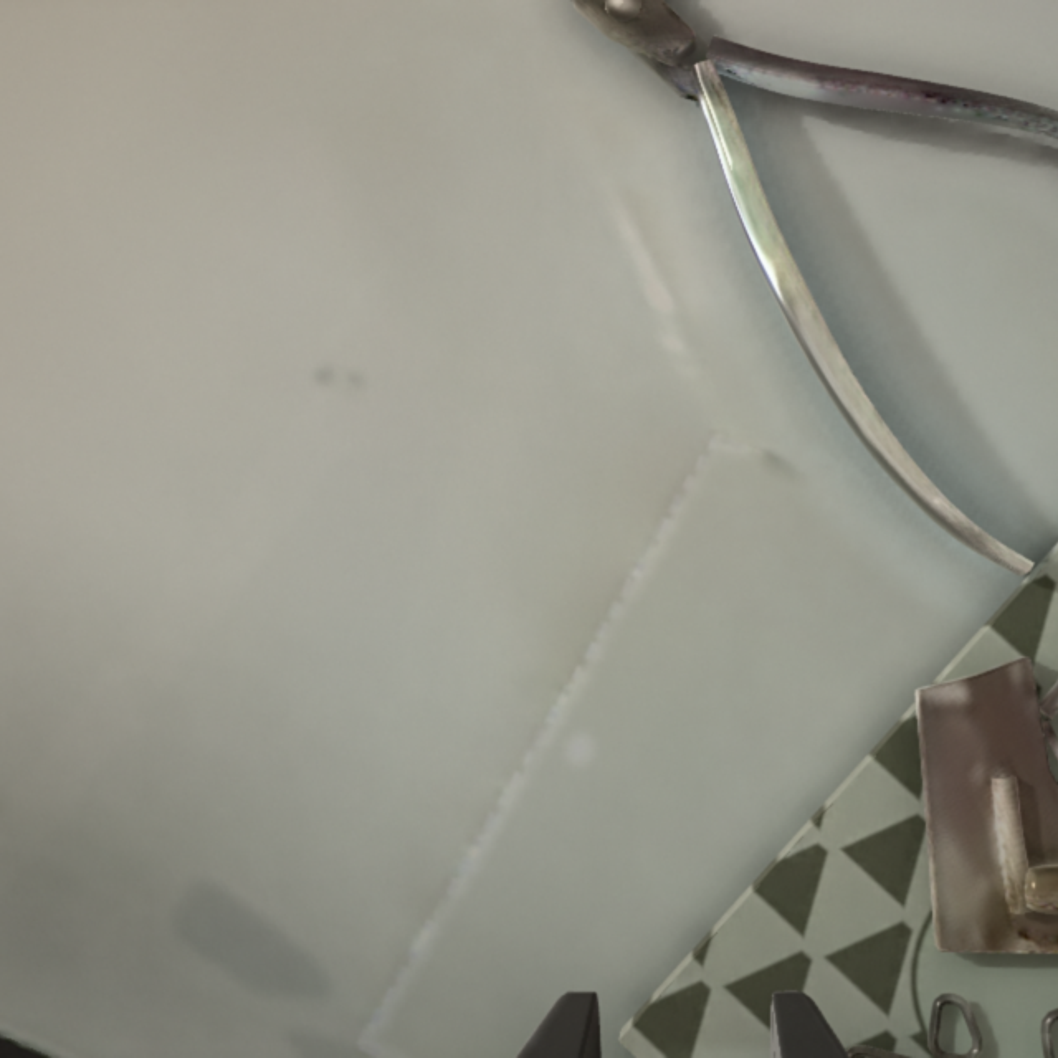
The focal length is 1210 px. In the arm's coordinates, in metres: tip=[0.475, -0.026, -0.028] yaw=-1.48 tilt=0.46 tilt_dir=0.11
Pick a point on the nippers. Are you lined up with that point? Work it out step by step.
Nippers: pixel (670, 40)
Where the gripper would land: (694, 905)
Gap right in the picture ≈ -0.004 m
Gap up in the picture ≈ 0.116 m
Picture right, in the arm's axes = (cos(yaw), sin(yaw)) = (cos(-1.48), sin(-1.48)) = (0.091, -0.996)
Picture up, in the arm's axes = (-sin(yaw), cos(yaw)) = (0.996, 0.091)
Move = gap right × picture right + gap up × picture up = -0.004 × (0.091, -0.996) + 0.116 × (0.996, 0.091) = (0.115, 0.015) m
Target = tip + move = (0.475, -0.026) + (0.115, 0.015) = (0.590, -0.011) m
Length of the move = √(0.115² + 0.015²) = 0.116 m
Lined up (within 0.02 m)? 0.116 ≥ 0.02, so no
